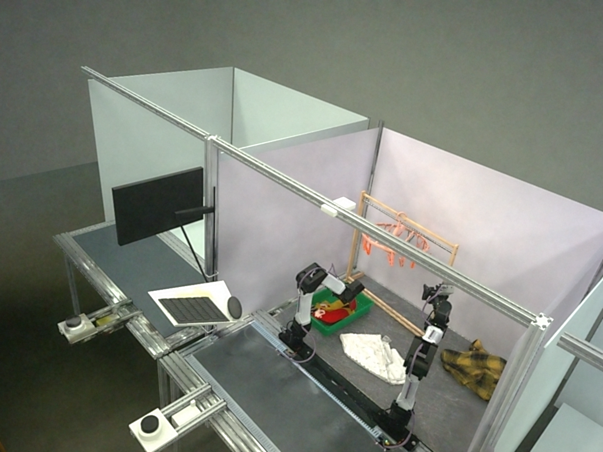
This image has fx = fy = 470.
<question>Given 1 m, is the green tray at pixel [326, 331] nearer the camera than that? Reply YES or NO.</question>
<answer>NO</answer>
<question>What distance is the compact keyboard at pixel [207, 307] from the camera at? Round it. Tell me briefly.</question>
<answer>Somewhere near 1.9 m.</answer>
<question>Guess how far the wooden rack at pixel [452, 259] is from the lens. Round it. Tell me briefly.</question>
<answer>Approximately 2.1 m.</answer>
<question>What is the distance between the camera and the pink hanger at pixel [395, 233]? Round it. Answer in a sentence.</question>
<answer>That's 2.3 m.</answer>
